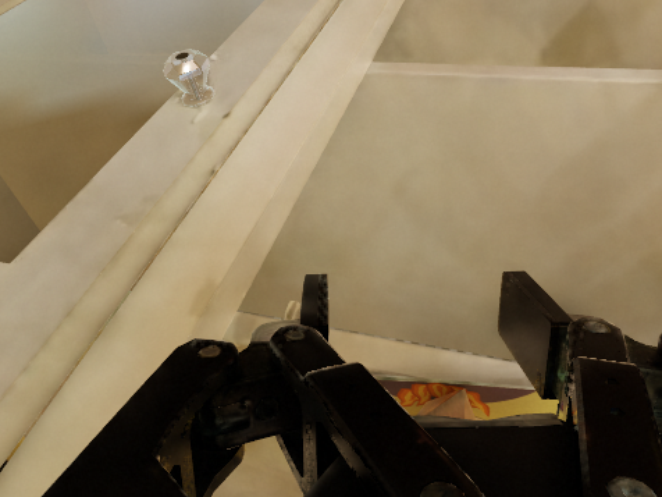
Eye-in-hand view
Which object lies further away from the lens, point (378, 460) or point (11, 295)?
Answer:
I'd go with point (11, 295).
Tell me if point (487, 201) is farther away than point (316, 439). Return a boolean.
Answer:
True
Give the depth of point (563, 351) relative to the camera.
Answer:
12.7 centimetres.
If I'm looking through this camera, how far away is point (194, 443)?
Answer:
12.0 centimetres from the camera.
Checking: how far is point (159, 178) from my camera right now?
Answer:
Roughly 30.7 centimetres.
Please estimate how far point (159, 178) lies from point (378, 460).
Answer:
The distance is about 26.2 centimetres.
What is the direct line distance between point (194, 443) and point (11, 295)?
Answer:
Somewhere around 18.6 centimetres.
